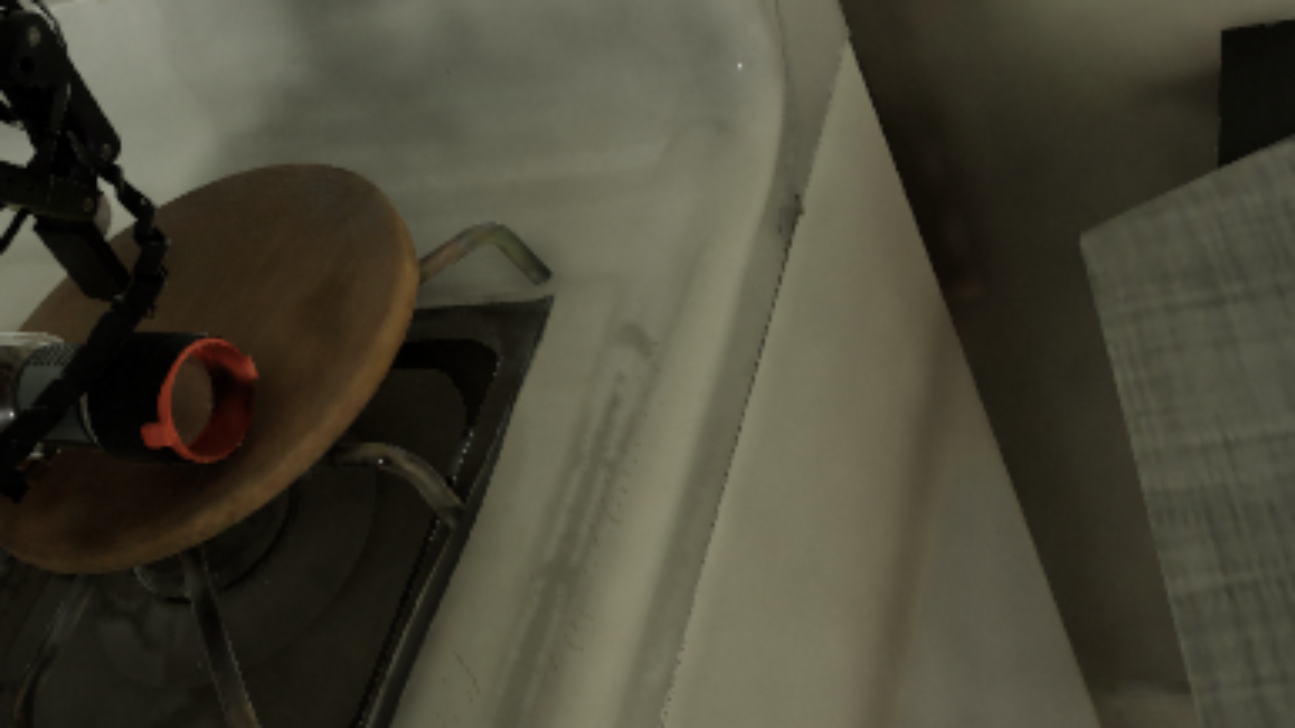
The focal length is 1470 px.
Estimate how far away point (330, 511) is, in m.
0.525
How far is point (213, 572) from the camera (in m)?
0.509
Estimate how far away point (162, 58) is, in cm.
61.2
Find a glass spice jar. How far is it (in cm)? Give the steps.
Location: (196, 414)
Endpoints: (147, 332), (147, 462)
Size in pixels = 462 - 332 = 130 px
Actual size ≈ 4.0 cm
Distance = focal length * actual size / size in pixels = 1470 * 4.0 / 130 = 45.2 cm
